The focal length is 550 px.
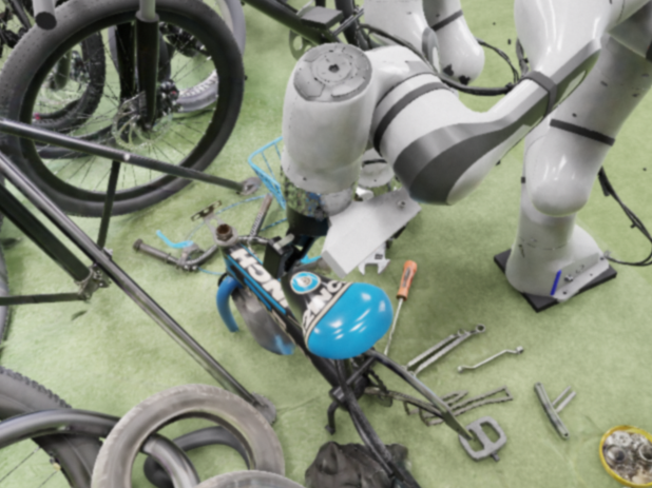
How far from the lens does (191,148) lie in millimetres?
1816

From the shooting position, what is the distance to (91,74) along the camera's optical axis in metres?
1.816

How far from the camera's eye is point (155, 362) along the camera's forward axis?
1.265 m

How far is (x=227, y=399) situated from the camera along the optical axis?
1.041m

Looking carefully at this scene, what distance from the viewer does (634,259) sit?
1.206 metres

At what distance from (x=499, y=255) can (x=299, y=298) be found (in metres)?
0.635

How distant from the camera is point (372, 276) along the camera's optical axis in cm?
131.4

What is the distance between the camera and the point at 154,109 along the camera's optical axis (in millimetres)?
1334

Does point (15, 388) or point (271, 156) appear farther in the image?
point (271, 156)

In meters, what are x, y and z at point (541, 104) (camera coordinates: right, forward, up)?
(0.213, 0.531, 0.138)

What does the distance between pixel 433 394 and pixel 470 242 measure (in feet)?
1.731

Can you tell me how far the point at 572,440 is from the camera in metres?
0.974

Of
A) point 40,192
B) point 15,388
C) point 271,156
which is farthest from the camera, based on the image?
point 271,156

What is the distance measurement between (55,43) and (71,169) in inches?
31.92

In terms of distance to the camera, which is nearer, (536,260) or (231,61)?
(536,260)

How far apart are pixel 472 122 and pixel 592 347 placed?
30.42 inches

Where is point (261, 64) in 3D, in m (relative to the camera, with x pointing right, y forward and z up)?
(-0.249, 2.111, 0.690)
